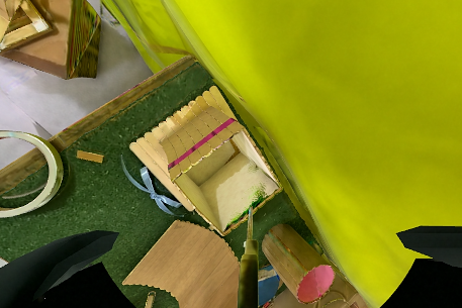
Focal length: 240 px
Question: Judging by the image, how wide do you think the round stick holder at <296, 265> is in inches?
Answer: 2.5

